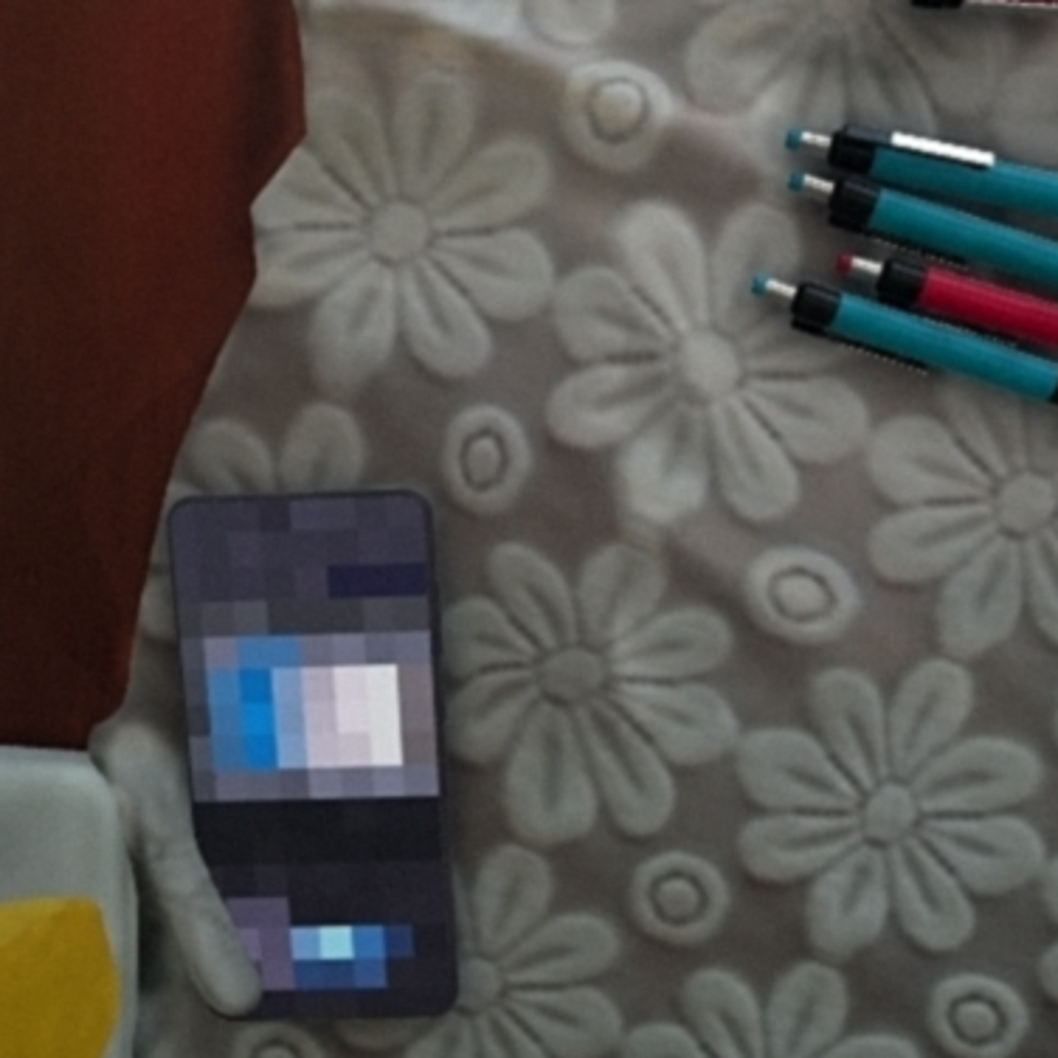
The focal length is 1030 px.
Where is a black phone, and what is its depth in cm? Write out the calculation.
Position in the image: (339, 718)
Opposite edges: (299, 492), (328, 1021)
Size in pixels = sqrt((328 - 299)^2 + (1021 - 492)^2) = 530 px
True size: about 16.1 cm
Distance from the camera = focal length * true size / size in pixels = 1030 * 16.1 / 530 = 31.3 cm
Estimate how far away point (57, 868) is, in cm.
29.8
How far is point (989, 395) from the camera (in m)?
0.290
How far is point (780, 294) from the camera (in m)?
0.282
